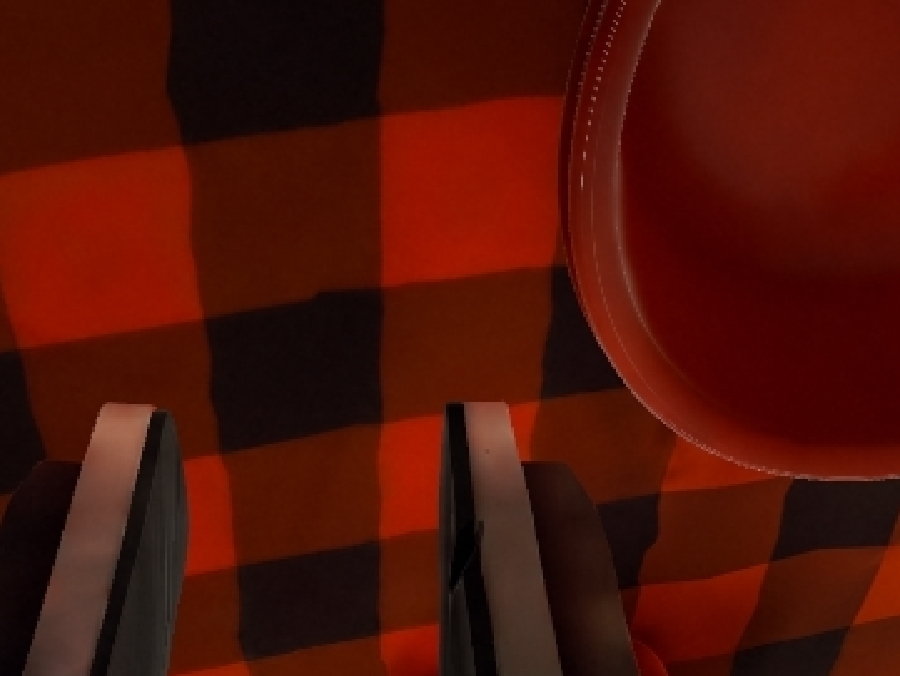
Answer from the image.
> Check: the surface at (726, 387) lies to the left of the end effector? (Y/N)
N
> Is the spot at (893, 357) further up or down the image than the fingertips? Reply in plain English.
The spot at (893, 357) is further up in the image.
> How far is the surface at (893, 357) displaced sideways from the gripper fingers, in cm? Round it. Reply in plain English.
Something like 12 centimeters right.
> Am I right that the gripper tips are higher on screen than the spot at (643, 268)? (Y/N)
N.
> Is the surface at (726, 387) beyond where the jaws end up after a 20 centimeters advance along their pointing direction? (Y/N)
N
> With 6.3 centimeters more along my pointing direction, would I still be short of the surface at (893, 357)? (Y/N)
Y
